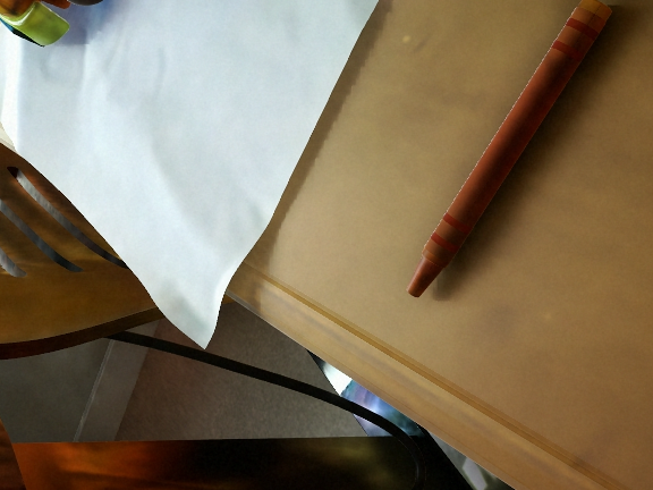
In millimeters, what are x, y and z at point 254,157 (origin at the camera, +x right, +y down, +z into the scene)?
(-25, -31, 252)

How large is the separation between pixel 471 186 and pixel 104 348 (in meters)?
1.415

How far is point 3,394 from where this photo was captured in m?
1.370

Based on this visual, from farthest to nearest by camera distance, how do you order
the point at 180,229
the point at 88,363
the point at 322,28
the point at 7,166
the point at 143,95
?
1. the point at 88,363
2. the point at 7,166
3. the point at 143,95
4. the point at 180,229
5. the point at 322,28

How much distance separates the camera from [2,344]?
1.188ft

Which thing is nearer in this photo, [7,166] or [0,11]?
[0,11]

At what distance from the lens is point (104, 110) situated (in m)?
0.321

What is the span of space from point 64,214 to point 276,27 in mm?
402

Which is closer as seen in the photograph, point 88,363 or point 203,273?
point 203,273

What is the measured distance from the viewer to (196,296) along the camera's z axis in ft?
0.843

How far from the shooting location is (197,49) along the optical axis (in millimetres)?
286

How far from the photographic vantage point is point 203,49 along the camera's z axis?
0.930ft

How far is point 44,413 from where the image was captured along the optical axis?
1.446 metres

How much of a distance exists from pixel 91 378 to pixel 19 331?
1.166 m

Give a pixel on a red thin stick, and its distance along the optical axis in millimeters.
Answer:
(493,177), 183 millimeters

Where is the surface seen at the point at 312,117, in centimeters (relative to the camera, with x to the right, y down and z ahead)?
(-0.5, -4.2, 23.5)

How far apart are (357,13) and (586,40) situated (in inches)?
3.17

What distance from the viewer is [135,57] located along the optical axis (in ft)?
1.035
